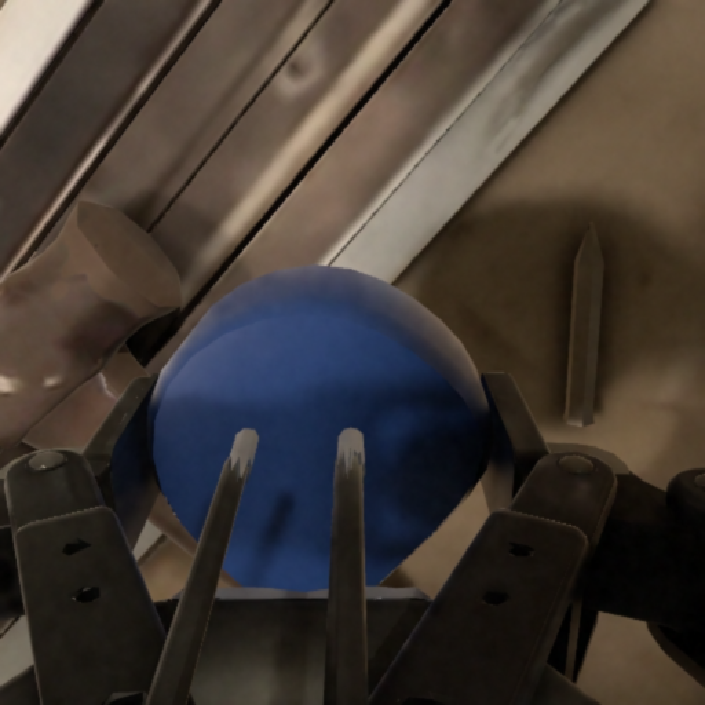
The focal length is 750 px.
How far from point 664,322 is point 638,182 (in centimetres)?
4.6

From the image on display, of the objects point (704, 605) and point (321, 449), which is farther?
point (321, 449)

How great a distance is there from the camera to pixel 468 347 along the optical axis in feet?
0.806

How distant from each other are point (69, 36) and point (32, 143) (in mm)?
32

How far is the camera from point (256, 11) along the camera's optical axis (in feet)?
0.672

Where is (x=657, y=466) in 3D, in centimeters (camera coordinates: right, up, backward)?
(10.5, -3.9, -25.9)

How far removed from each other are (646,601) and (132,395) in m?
0.094

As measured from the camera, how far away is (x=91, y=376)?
0.677 ft

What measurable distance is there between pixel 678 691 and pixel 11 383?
26.4 centimetres

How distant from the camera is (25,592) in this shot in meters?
0.078

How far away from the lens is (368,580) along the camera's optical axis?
144 millimetres

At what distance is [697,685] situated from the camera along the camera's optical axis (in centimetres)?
28.9

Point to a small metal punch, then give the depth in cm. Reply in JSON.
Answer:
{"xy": [577, 383], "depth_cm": 24.0}

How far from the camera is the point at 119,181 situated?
22.1 centimetres

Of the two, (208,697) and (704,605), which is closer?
(208,697)

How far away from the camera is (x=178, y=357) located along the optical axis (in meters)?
0.133

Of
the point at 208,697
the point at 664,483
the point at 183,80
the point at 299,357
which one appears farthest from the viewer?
the point at 664,483

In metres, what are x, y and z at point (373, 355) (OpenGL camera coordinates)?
(0.004, -0.001, -0.129)
